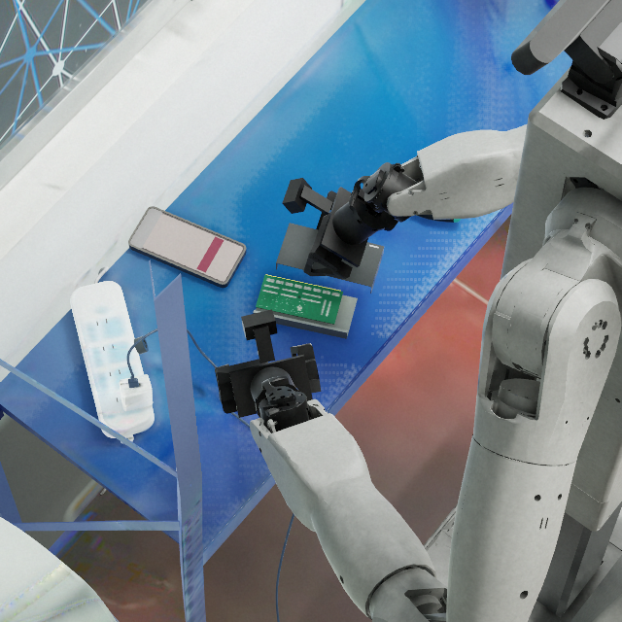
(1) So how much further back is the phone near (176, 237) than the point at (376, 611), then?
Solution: approximately 70 centimeters
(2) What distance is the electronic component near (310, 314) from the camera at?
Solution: approximately 289 centimeters
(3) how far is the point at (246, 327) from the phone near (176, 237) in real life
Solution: approximately 41 centimeters
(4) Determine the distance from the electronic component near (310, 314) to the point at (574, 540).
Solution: approximately 51 centimeters
